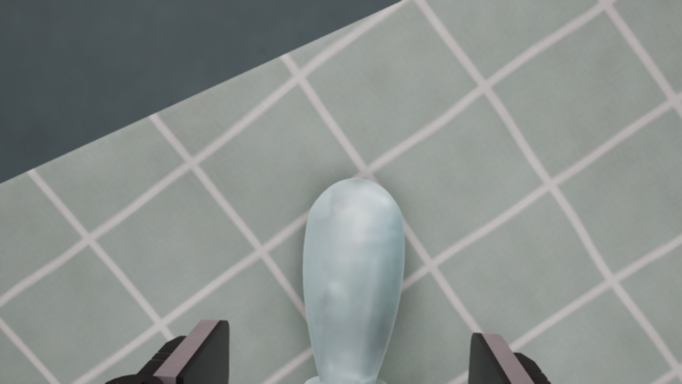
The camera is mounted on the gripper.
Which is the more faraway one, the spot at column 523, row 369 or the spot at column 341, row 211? spot at column 341, row 211
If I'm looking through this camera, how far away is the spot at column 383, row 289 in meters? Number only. 0.154
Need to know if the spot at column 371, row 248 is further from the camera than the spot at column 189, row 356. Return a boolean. True
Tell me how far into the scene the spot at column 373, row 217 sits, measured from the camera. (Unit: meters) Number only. 0.155
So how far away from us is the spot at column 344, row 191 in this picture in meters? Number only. 0.160
